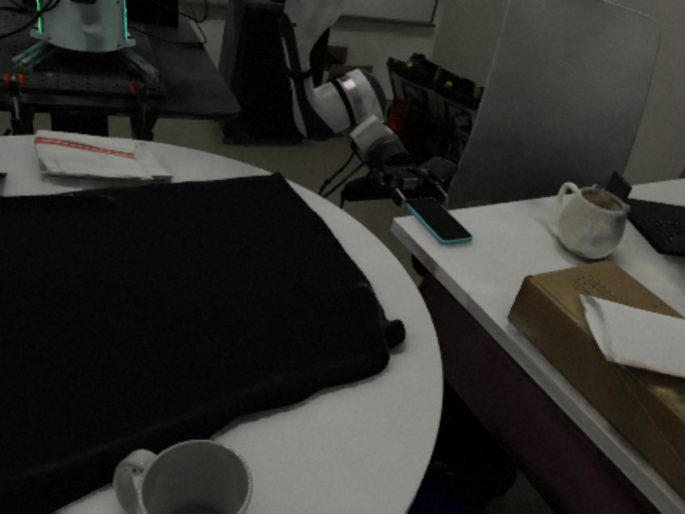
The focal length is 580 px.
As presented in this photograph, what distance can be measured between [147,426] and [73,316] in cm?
18.7

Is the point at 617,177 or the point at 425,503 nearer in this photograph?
the point at 425,503

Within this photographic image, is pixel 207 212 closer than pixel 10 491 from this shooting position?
No

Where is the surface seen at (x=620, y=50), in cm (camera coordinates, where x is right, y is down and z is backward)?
(71.3, -53.0, -146.0)

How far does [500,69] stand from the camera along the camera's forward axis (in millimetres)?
1411

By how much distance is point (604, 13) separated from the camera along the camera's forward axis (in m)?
1.438

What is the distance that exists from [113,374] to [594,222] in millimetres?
786

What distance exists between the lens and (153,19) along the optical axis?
5.069 feet

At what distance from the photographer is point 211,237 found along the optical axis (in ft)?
2.822

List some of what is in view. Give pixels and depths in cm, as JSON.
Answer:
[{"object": "phone", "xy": [437, 220], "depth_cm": 102.4}, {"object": "white folded cloth", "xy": [69, 164], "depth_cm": 91.8}, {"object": "white paper packet", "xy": [640, 336], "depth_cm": 68.5}]

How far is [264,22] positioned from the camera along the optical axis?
2567 mm

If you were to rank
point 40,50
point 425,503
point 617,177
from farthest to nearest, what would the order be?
point 617,177 → point 40,50 → point 425,503

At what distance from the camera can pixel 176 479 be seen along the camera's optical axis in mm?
482

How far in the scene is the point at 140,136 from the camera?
1111mm

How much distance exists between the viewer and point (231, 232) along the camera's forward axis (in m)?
0.882

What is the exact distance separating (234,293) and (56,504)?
326 mm

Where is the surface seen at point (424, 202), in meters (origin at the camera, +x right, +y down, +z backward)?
(0.153, -0.102, -1.074)

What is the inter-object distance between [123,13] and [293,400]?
0.909m
